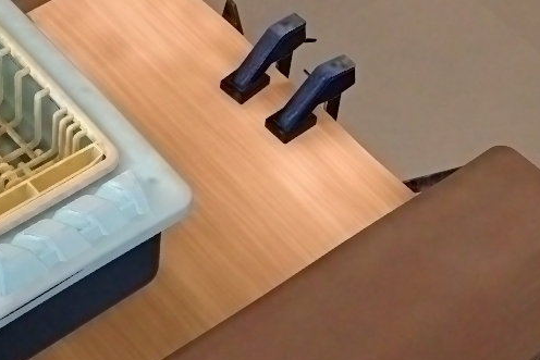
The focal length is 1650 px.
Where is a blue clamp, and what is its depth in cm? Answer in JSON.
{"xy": [322, 76], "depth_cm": 126.8}
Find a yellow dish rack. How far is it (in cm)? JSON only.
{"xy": [23, 208], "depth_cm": 109.1}
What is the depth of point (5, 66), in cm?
120.4
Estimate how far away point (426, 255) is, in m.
1.101
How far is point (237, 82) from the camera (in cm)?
129.1
